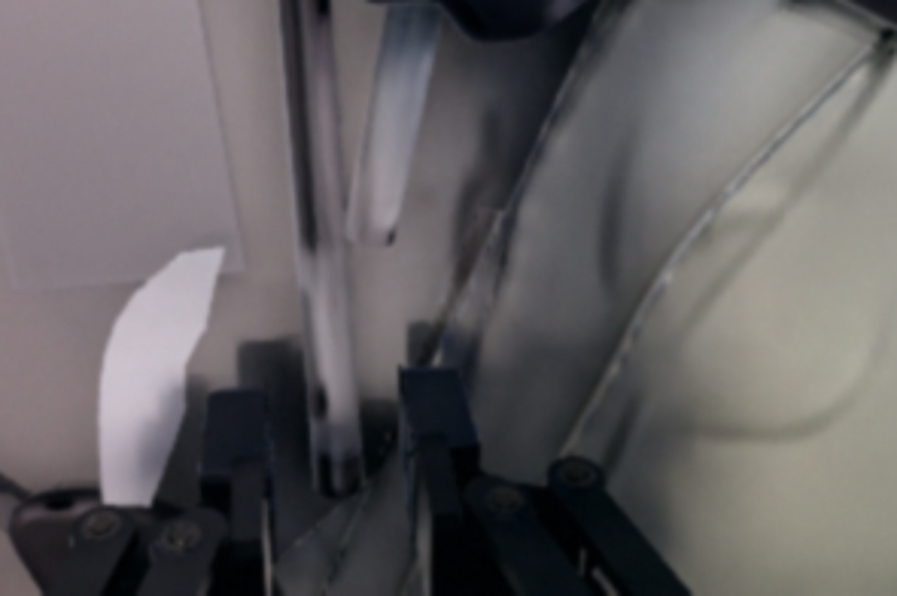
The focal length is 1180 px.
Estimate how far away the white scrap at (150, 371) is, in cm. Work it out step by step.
True size ~ 1.4 cm
Opposite edges: (103, 359), (185, 380)
Size in the image = sqrt((185 - 103)**2 + (380 - 359)**2) = 85 px
Distance from the camera = focal length * true size / size in the image = 1180 * 1.4 / 85 = 19.4 cm
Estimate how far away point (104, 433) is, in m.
0.182
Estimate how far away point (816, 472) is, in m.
0.195
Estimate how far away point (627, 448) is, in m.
0.191
